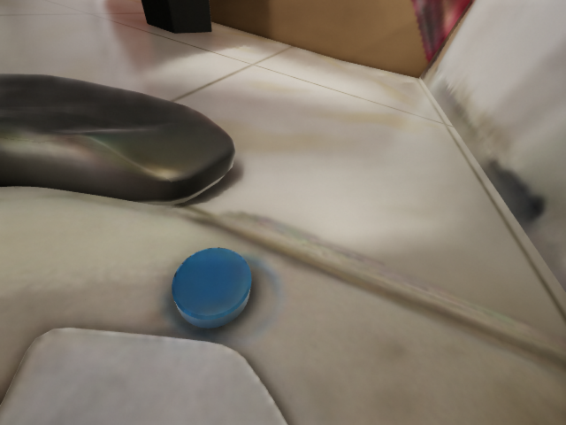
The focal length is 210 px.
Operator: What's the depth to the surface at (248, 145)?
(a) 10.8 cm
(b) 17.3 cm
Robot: b
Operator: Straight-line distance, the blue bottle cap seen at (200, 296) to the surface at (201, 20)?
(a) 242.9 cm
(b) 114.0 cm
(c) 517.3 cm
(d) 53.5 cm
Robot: d
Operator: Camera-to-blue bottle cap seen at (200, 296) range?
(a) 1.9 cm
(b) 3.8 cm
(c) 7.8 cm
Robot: c
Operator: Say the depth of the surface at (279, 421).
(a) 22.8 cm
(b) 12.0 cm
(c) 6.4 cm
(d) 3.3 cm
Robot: c
